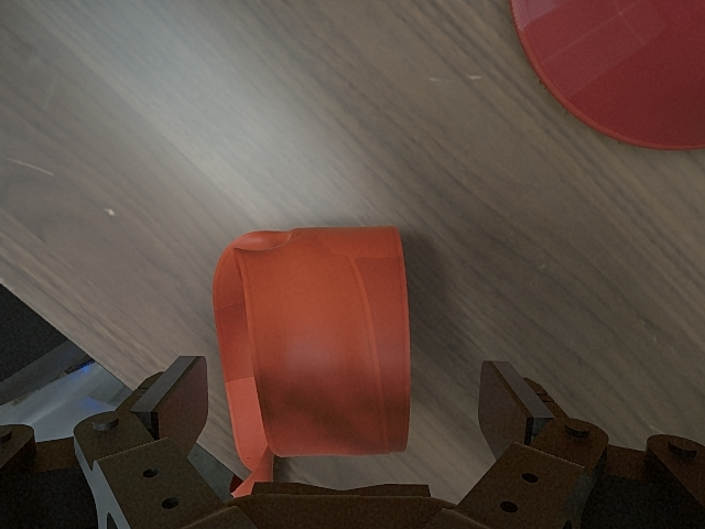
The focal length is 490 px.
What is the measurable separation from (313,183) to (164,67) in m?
0.08

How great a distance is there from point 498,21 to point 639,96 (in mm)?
67

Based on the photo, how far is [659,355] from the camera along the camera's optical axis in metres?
0.24

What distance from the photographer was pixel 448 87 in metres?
0.22

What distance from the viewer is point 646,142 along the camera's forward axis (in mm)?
216

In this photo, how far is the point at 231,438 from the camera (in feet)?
0.83

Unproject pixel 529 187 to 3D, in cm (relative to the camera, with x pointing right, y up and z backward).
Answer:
(8.3, 3.6, -22.7)

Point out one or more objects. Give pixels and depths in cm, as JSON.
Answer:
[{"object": "orange-red cylinder", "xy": [300, 339], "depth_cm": 15.1}]

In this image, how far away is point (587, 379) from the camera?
0.25 metres

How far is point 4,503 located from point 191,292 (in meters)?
0.15

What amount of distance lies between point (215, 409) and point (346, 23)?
0.640 ft

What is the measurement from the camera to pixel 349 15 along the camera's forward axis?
0.21 meters

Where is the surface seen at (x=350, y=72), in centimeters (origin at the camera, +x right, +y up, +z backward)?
(-0.1, 8.5, -21.6)

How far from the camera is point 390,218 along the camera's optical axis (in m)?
0.23

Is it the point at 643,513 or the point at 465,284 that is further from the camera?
the point at 465,284

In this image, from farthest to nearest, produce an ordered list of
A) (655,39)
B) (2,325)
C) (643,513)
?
(2,325)
(655,39)
(643,513)

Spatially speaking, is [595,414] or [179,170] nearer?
[179,170]

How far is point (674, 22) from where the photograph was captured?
0.17 metres
